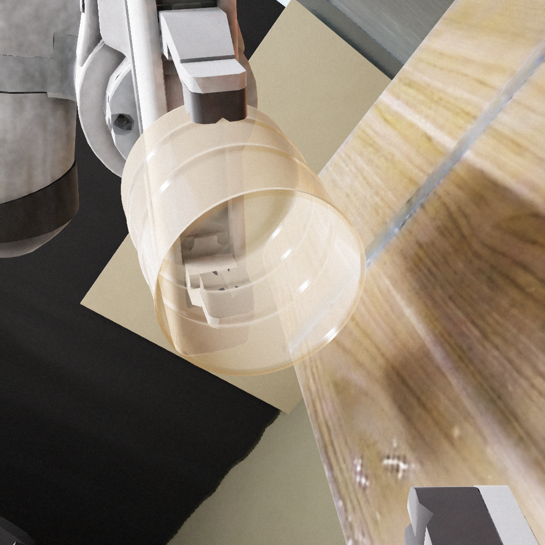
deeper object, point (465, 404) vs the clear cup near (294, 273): Point (465, 404)
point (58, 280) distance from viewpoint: 1.96 m
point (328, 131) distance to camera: 1.85 m
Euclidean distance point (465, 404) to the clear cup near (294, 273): 0.18 m
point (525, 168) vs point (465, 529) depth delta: 0.33 m
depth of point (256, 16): 1.71 m
